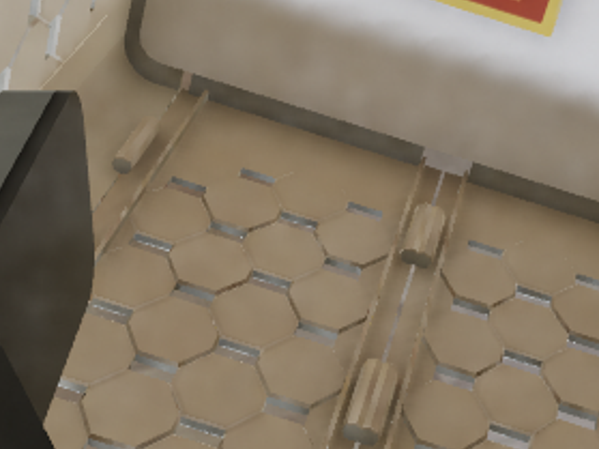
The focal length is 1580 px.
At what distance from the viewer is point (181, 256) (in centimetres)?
53.4

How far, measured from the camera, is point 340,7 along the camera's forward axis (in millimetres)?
595

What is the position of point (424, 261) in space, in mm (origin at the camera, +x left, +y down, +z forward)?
(-44, 13, 561)

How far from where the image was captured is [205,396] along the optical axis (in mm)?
476

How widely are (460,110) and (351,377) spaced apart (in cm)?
15.2

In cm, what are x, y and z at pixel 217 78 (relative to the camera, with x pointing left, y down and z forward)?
(3.2, -5.7, 62.2)

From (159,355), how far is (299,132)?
6.50 inches

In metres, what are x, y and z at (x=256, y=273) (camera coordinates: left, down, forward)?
(0.014, 0.017, 0.539)

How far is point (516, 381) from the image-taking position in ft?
1.696

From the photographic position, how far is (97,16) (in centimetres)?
56.5

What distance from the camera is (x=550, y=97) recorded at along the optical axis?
1.948 feet

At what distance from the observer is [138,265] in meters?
0.525

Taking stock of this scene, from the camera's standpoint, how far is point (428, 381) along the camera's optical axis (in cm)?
50.7

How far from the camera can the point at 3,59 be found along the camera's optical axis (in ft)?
1.541
